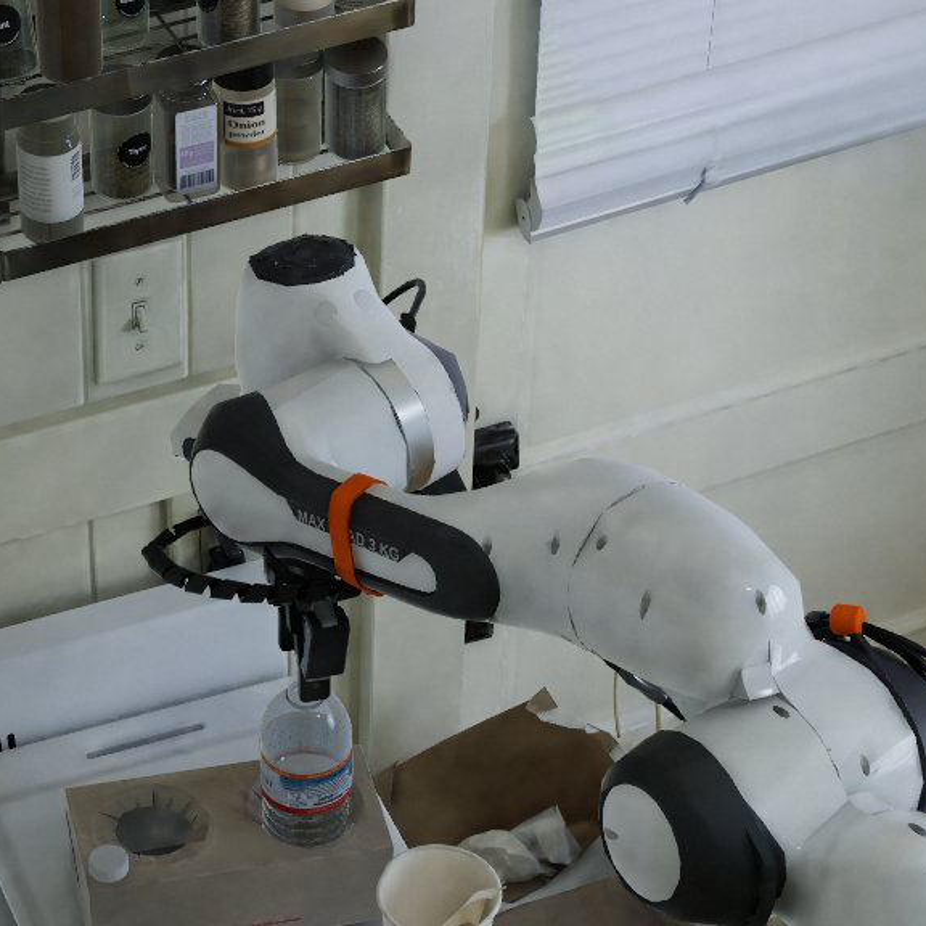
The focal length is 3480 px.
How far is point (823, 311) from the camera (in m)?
3.10
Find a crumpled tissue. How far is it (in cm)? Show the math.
Location: (544, 827)
Edge pixels: (512, 829), (529, 874)
Span in the image = sqrt((529 - 512)**2 + (874 - 829)**2) = 48 px
True span ~ 4.0 cm
Distance from the camera = focal length * true span / span in the image = 3480 * 4.0 / 48 = 290.0 cm
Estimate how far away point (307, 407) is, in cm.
212.1
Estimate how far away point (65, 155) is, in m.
2.33
